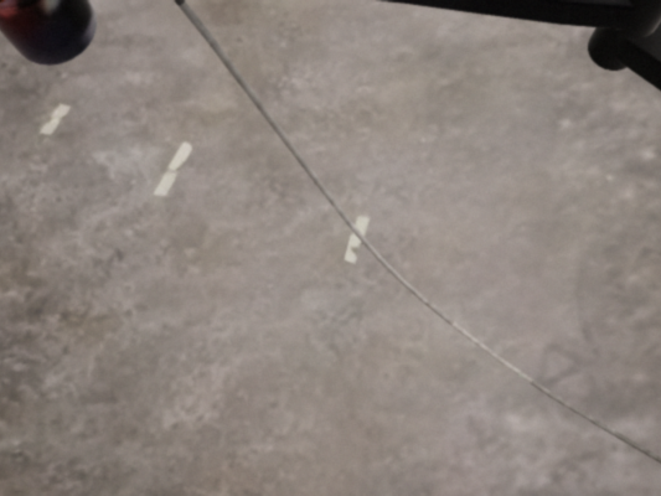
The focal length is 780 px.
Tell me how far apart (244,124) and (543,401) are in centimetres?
79.0

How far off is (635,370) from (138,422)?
0.91m

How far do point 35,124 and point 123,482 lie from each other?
74.0cm

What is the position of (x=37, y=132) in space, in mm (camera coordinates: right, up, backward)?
(-597, 236, -1587)

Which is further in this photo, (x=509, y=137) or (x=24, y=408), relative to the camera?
(x=509, y=137)

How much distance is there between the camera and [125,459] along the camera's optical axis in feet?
4.59

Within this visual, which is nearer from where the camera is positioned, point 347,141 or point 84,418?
point 84,418

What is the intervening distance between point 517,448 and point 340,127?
27.75 inches

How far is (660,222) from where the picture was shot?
4.920 feet

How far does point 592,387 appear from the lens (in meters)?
1.42

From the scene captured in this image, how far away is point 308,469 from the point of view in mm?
1387

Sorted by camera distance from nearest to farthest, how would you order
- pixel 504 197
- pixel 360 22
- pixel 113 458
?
pixel 113 458 → pixel 504 197 → pixel 360 22

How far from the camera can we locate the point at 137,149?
1.57 metres

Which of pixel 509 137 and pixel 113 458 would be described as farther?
pixel 509 137

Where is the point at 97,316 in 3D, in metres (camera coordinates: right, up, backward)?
(-0.442, -0.130, -1.475)

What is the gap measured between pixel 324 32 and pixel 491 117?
0.39m

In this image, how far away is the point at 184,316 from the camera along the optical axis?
4.825 ft

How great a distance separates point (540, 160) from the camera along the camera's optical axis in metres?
1.54

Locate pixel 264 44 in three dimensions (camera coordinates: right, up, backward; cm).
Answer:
(-13.8, 42.8, -163.1)

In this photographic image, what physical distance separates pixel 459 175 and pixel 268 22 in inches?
20.53

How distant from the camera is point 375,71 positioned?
1.61 m

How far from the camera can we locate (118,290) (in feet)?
4.88

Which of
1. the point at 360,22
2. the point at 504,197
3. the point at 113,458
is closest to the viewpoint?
the point at 113,458
